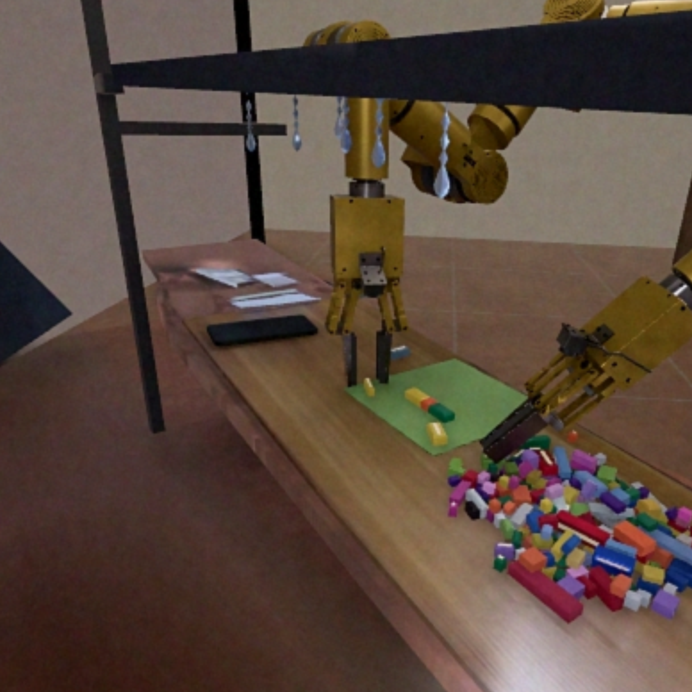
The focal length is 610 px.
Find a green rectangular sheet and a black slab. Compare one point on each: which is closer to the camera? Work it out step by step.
Green rectangular sheet: at (462, 387), depth ≈ 81.2 cm
Black slab: at (252, 330), depth ≈ 93.7 cm
Comparison: 81.2 < 93.7
Answer: green rectangular sheet
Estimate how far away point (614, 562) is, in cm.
48.3
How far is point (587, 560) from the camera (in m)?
0.512
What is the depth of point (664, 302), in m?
0.562
